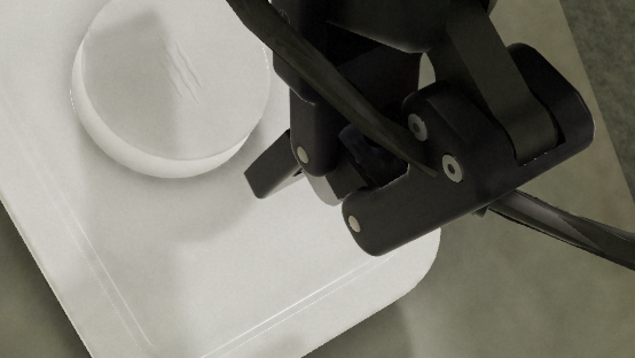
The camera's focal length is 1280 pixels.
**Let me know the depth of the spot at (459, 46).**
0.220 meters

**Where along the depth axis is the spot at (235, 121), counting from the camera?**
0.335 meters

**Estimate depth: the spot at (565, 333).**
0.397 meters

**For the spot at (586, 226) and the spot at (144, 30), whose distance to the camera is larger?**
the spot at (144, 30)

**Verify: the spot at (496, 59) has smaller depth from the camera than the spot at (178, 70). True or false?**
true

